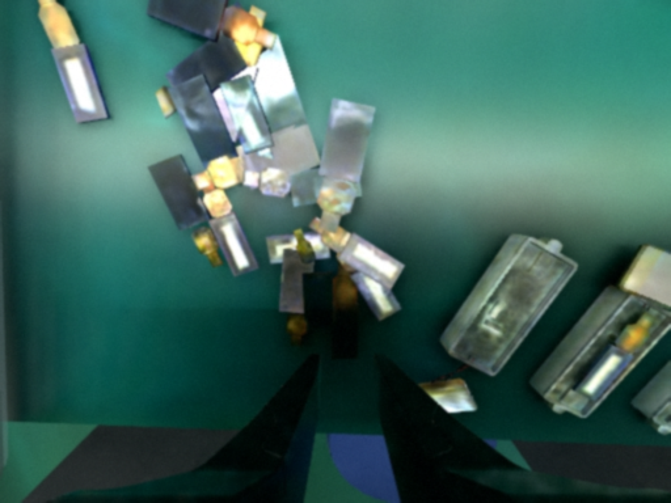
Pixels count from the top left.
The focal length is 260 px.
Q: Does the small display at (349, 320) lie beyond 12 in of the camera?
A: No.
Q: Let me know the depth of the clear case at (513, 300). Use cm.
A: Approximately 11.0 cm.
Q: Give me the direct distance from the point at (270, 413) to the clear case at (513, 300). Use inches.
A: Approximately 4.1 in.
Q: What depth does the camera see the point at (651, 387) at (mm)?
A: Approximately 126 mm.
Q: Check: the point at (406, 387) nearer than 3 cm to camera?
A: No.
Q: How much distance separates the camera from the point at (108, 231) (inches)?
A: Approximately 4.4 in.
